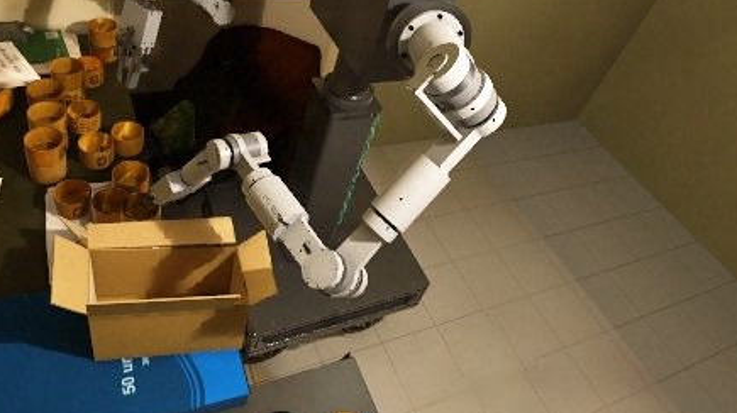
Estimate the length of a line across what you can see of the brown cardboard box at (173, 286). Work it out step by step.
Real size ≈ 37.5 cm
Edges: (51, 294), (276, 281)
Size in pixels = sqrt((276 - 51)^2 + (294 - 281)^2) = 225 px
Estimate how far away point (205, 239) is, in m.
1.115
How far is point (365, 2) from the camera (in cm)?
117.1
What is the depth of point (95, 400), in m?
1.003
